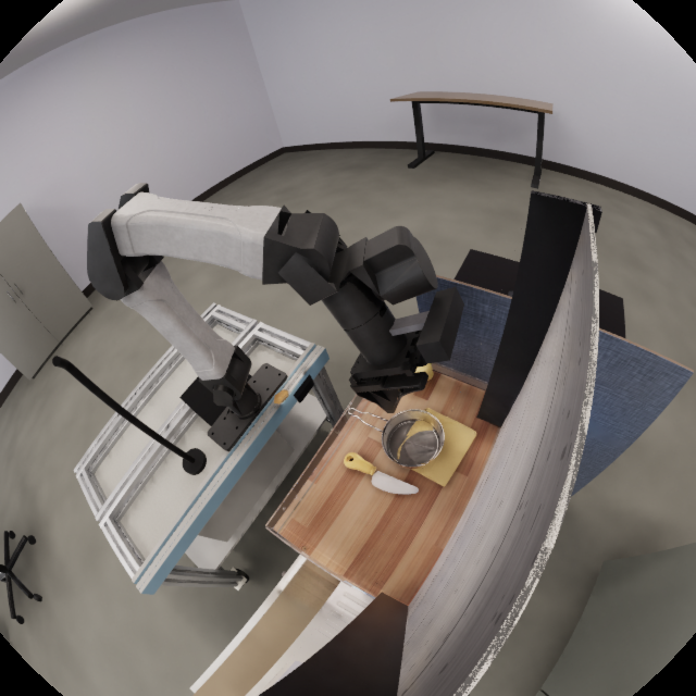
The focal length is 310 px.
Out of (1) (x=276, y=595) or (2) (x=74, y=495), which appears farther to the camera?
(2) (x=74, y=495)

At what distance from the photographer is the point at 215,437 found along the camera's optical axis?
0.55m

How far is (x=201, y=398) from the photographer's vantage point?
625 mm

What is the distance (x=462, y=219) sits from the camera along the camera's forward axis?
1.85m

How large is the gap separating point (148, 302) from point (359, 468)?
1.286 feet

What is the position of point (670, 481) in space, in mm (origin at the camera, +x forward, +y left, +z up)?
(623, -1207, -499)

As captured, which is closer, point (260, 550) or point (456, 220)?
point (260, 550)

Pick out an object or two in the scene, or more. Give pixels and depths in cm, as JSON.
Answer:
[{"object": "silver metal pan", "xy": [422, 443], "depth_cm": 48.2}, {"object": "knife", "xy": [394, 483], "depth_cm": 44.7}]

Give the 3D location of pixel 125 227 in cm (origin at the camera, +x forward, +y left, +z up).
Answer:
(24.6, 23.0, 12.4)

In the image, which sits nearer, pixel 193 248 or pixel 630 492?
pixel 193 248

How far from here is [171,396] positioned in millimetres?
719

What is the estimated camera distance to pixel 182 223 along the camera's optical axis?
9.96 inches

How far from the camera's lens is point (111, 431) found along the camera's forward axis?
633mm

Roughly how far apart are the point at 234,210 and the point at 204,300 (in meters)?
1.74

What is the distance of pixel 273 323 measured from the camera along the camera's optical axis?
152.8 centimetres

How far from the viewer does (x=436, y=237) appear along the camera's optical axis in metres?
1.75

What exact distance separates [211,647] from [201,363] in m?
1.03

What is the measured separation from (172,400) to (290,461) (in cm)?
37.6
